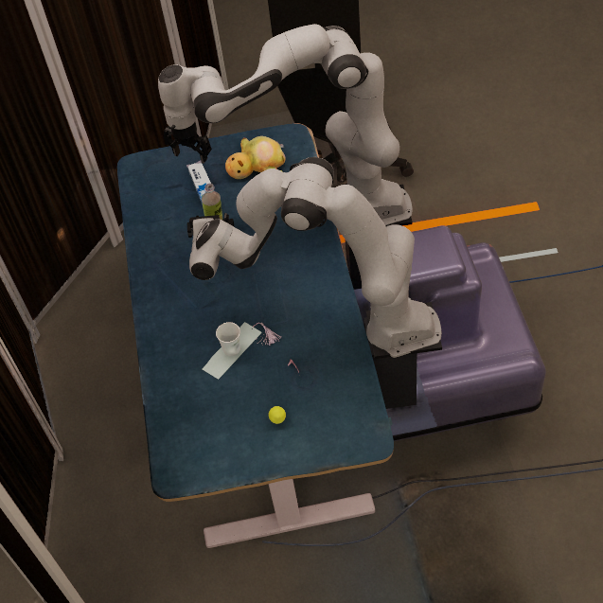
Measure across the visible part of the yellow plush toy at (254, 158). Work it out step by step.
Real span ≈ 11.3 cm
Edges: (250, 141), (258, 172)
Apparent span = √((258 − 250)² + (172 − 141)²) = 32 px
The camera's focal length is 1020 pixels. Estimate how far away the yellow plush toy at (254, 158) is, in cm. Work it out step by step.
Distance from the camera = focal length × real span / apparent span = 1020 × 11.3 / 32 = 360.2 cm
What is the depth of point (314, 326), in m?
3.183
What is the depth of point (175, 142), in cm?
305.0
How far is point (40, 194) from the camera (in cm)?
388.5
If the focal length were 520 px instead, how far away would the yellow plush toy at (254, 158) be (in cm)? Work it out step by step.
Distance from the camera = focal length × real span / apparent span = 520 × 11.3 / 32 = 183.6 cm
